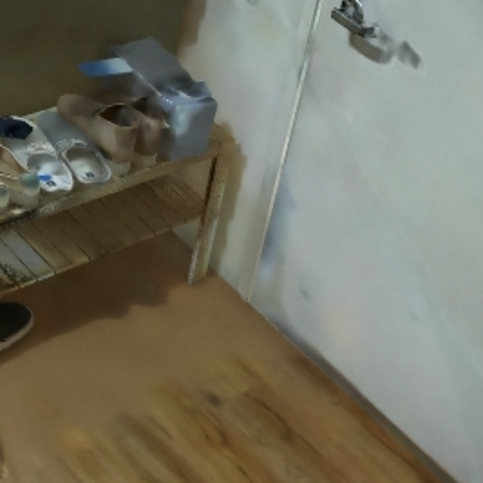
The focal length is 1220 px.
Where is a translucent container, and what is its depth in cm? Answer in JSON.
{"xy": [194, 107], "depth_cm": 266.1}
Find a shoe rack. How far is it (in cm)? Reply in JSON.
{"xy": [20, 255], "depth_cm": 271.3}
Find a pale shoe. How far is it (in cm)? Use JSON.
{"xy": [47, 122], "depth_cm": 265.7}
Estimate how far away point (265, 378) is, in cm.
291.0
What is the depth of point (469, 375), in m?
2.60
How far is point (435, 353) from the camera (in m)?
2.65
